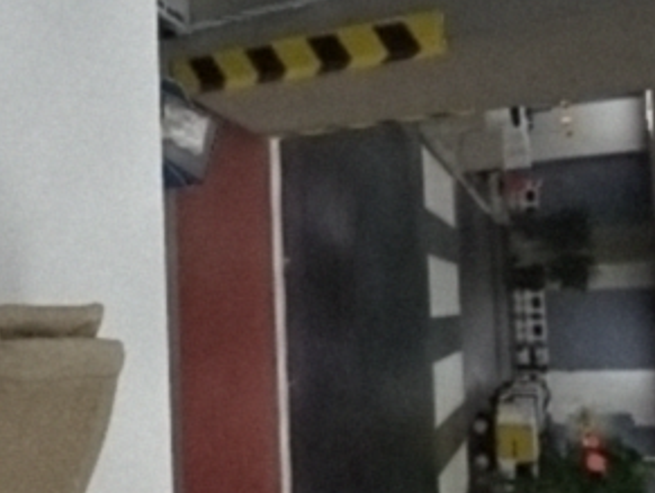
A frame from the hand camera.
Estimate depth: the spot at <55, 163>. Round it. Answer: 41 centimetres
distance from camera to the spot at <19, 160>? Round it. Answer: 38 centimetres
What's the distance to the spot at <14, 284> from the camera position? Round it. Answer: 37 centimetres
